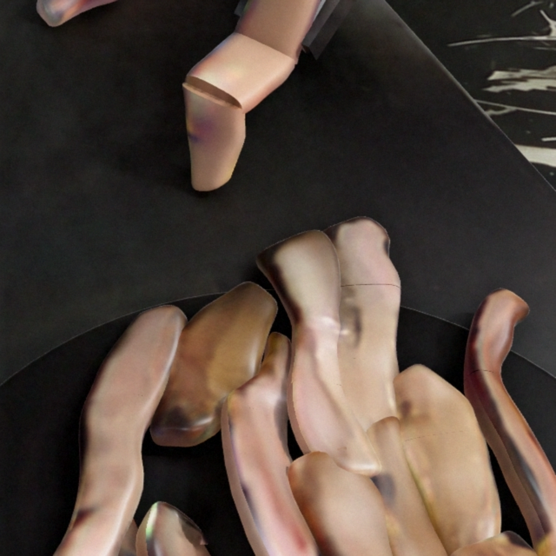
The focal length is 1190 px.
What is the Euclidean distance between the meat strip at (259,48) and the spot at (437,162) (meters)? 0.107 metres
Which one's further back, the spot at (437,162) or the spot at (171,331)? The spot at (437,162)
the camera and the meat strip at (259,48) less than 1 metre apart? Return a boolean. True
